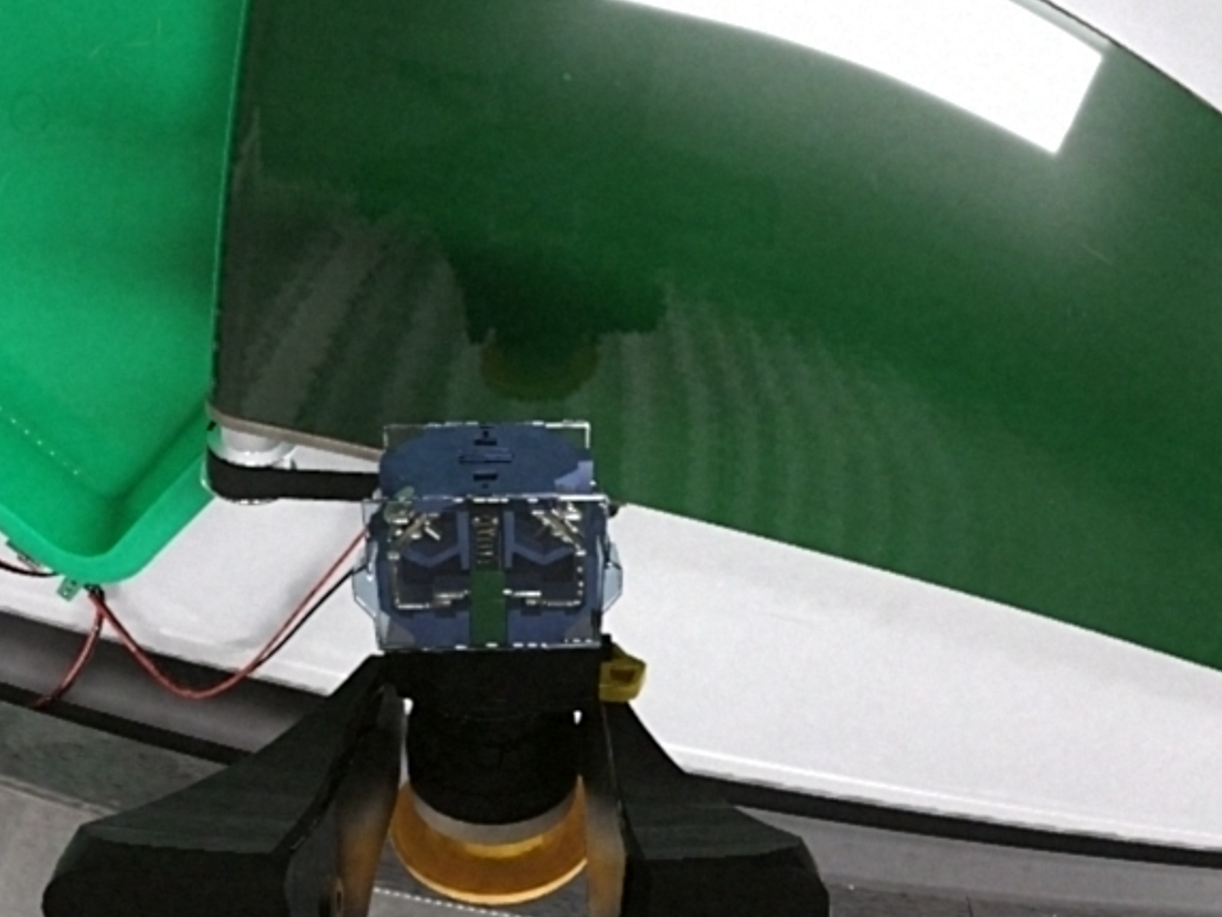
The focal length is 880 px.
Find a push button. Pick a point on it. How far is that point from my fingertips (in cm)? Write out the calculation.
Where the fingertips would meet: at (494, 707), depth ≈ 15.1 cm
Push button: at (500, 600), depth ≈ 11.5 cm
Ahead = object depth - fingertip depth = 11.5 - 15.1 = -3.6 cm
Right of the fingertips ≈ 0.2 cm
Down from the fingertips ≈ -1.9 cm
Total distance = sqrt(ahead^2 + right^2 + down^2) = sqrt((-3.6)^2 + 0.2^2 + (-1.9)^2) = 4.1 cm
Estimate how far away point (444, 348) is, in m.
0.187
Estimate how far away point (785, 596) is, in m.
0.319
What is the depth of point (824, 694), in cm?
35.3
